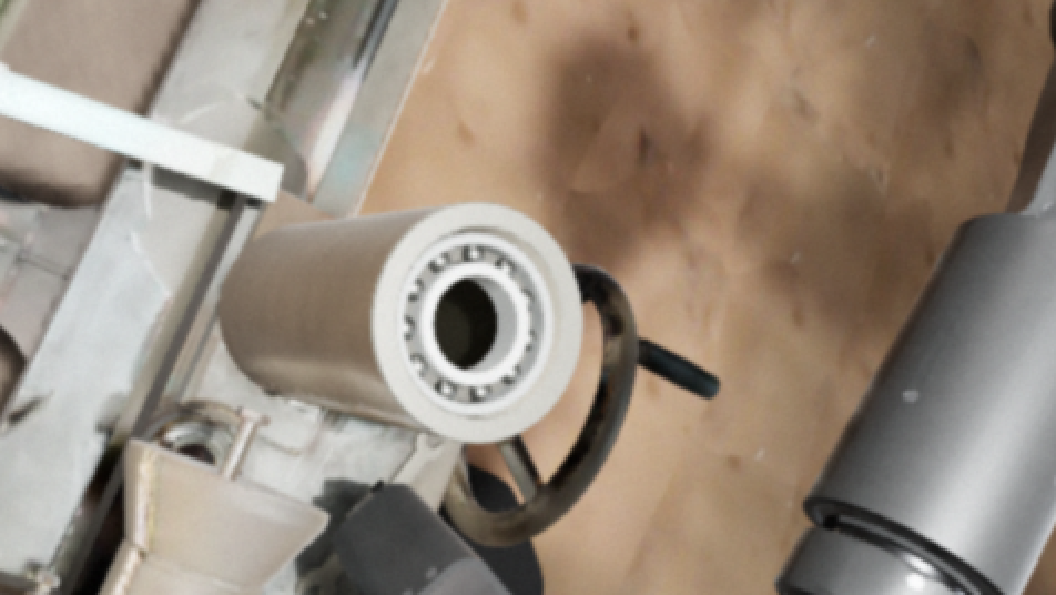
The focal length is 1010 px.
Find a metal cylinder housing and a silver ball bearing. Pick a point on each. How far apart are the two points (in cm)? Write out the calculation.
Metal cylinder housing: pixel (307, 336), depth ≈ 41.4 cm
Silver ball bearing: pixel (495, 389), depth ≈ 39.7 cm
Difference across the image ≈ 7.9 cm
Depth difference = 41.4 - 39.7 = 1.7 cm
Total distance = √(difference across the image² + depth difference²) = √(7.9² + 1.7²) = 8.1 cm
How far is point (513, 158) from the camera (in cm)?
145.3
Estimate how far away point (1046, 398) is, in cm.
27.1
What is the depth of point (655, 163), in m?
1.575
